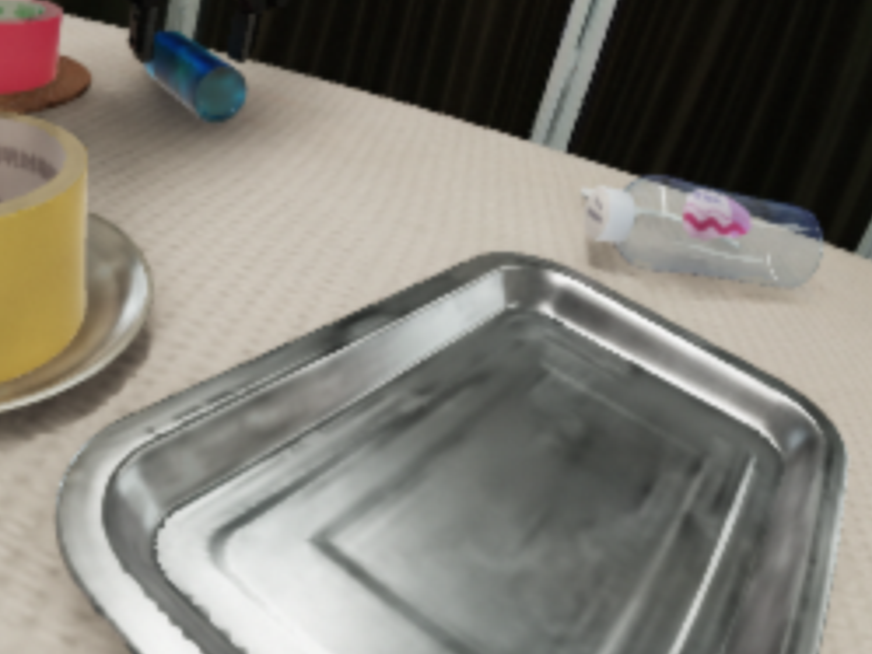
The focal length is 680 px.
Does the clear plastic bottle at column 782, row 257 measure less than 20 millimetres from side to side?
=> Nope.
Of the two, the clear plastic bottle at column 782, row 257 and the steel tray, which one is farther back?
=> The clear plastic bottle.
